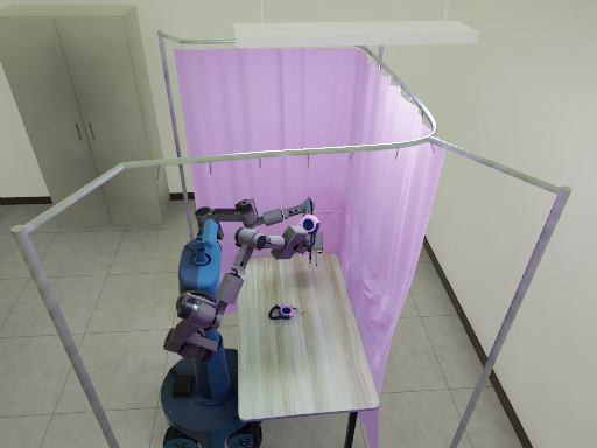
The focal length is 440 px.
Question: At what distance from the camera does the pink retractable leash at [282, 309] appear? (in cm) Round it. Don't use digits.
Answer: Two hundred twenty-seven centimetres

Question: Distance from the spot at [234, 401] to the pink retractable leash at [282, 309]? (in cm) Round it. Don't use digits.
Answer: Sixty centimetres

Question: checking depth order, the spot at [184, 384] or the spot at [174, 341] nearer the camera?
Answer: The spot at [174, 341]

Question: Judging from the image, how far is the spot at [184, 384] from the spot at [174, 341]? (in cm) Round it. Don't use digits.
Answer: Ninety-seven centimetres

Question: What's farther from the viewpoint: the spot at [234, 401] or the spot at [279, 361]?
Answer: The spot at [234, 401]

